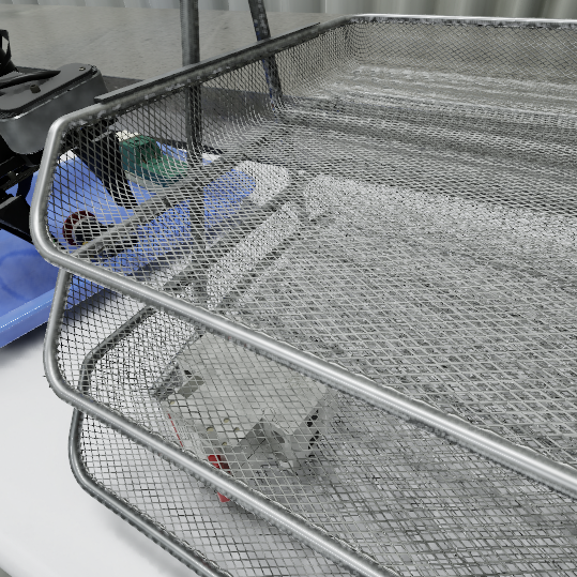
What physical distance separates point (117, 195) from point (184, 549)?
33.0 cm

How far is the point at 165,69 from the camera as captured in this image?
0.621 meters

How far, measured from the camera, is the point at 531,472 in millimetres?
83

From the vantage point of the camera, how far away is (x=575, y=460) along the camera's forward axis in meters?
0.085

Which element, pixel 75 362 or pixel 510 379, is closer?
pixel 510 379

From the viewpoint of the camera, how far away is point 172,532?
0.184 meters

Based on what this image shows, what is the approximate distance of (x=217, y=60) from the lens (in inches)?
9.54

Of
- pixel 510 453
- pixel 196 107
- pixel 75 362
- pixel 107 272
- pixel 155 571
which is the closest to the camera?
pixel 510 453

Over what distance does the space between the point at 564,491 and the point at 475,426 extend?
0.063 ft

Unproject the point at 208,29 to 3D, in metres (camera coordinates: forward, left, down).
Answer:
(0.866, 0.165, -0.536)

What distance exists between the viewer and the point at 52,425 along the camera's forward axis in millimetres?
279

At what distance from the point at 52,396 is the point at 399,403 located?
0.920 ft

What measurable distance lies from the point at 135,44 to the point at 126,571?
843 mm

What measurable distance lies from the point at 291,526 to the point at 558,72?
61.6 centimetres

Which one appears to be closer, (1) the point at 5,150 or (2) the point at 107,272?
(2) the point at 107,272

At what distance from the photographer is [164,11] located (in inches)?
43.79

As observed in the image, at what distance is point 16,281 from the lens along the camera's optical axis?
39.5 centimetres

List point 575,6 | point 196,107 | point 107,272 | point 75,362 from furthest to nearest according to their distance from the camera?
point 575,6 > point 75,362 > point 196,107 > point 107,272

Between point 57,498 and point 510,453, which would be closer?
point 510,453

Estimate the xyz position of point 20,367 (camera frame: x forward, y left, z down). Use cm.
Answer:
(31.9, 20.0, 5.9)

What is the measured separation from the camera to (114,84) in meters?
0.608

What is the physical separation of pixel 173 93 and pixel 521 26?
258 mm

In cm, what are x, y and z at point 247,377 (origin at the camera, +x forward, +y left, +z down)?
(20.3, 1.9, 4.3)
